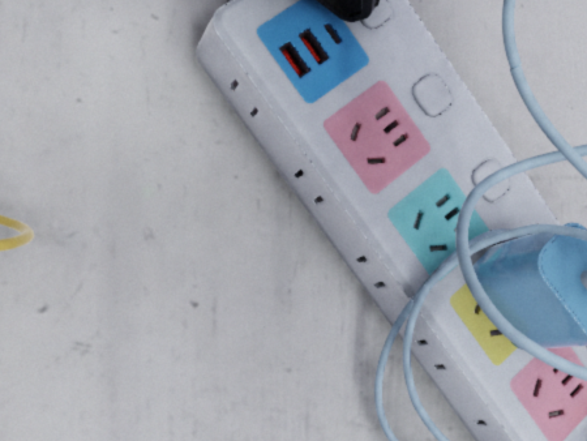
Operator: Who's farther from the camera here, the point at (531, 3) or the point at (52, 77)?
Robot: point at (531, 3)
Operator: In terms of depth, which comes first from the camera: the point at (215, 187) or the point at (13, 356)?
Robot: point at (13, 356)
Operator: distance from the point at (48, 274) to the point at (352, 168) (inches)? Digits only.
Robot: 4.7
Operator: How far back from the lens is the point at (352, 168) (inches)? Digits only.
Robot: 10.8
Operator: How far is the point at (174, 260) from me, looking through this camera (inches)? Digits only.
Robot: 10.8
Operator: For this image, determine the depth of the point at (48, 274). Use inches. Digits only.
Robot: 10.2
Operator: In three-dimensional space, how far apart are the point at (13, 356) and the point at (531, 3) (inches)? Digits only.
Robot: 11.4
